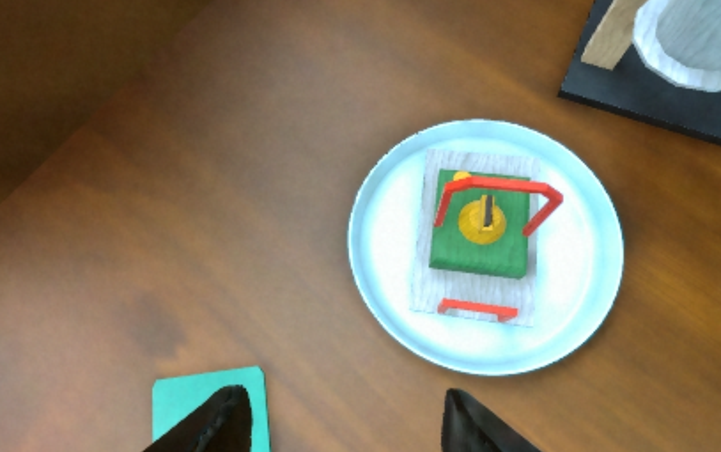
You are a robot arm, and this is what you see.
Operator: How far is the light blue plate at (562, 296) from me, looking through this camera?
Robot: Approximately 34.2 centimeters
Operator: How far is the spot at (112, 327) from me, looking through this camera?
Robot: Approximately 35.7 centimeters
Operator: How far is the green square block at (493, 231) from me, looking through this camera?
Robot: Approximately 32.4 centimeters
Operator: How far is the spot at (277, 422) from me, looking through this camera?
Robot: Approximately 33.0 centimeters
Operator: How far is the spot at (512, 34) from me, looking through this camera?
Robot: Approximately 41.3 centimeters
Operator: How far is the spot at (271, 399) from me, looking through this camera?
Robot: Approximately 33.5 centimeters
Operator: How far into the scene is the spot at (158, 25), counting from the camera?
Robot: Approximately 41.6 centimeters
Operator: Now find how far the light blue plate at (562, 296) is from the green square block at (493, 231).
Robot: Approximately 7.2 centimeters
